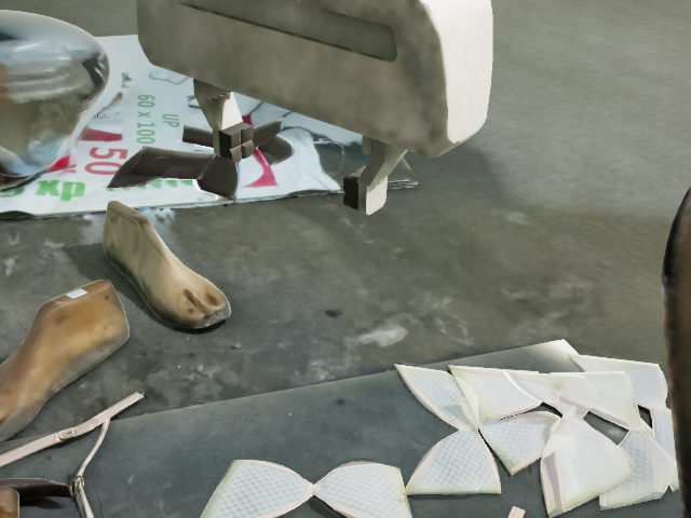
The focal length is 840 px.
Not the pixel distance, the real one: how far is the dark scrap near (x=171, y=166) from the spot at pixel (x=530, y=371)? No need to be exact.
Approximately 0.7 m.
Guess how far the dark scrap near (x=171, y=166) is from the lens. No need to be exact.
Approximately 1.4 m.
Find the distance between the spot at pixel (x=174, y=165) and the spot at pixel (x=292, y=353). No need to be exact.
Approximately 0.5 m.
How far is the spot at pixel (x=447, y=194) from where the picture was taken? No need to be exact.
Approximately 1.4 m.
